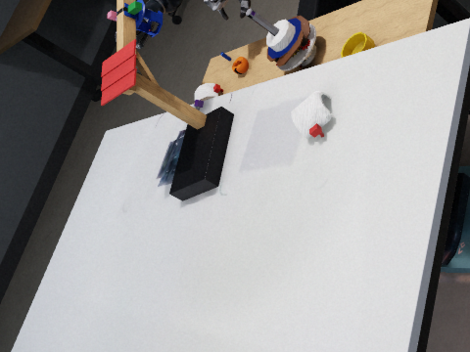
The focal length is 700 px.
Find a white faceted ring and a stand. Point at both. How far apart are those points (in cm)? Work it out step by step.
White faceted ring: at (283, 37), depth ≈ 158.1 cm
Stand: at (202, 139), depth ≈ 156.9 cm
Difference in the image plane ≈ 29.4 cm
Depth difference = 158.1 − 156.9 = 1.2 cm
Total distance = √(difference in the image plane² + depth difference²) = √(29.4² + 1.2²) = 29.4 cm
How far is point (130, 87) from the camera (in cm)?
143.9
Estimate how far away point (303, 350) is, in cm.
107.1
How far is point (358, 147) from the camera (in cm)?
121.3
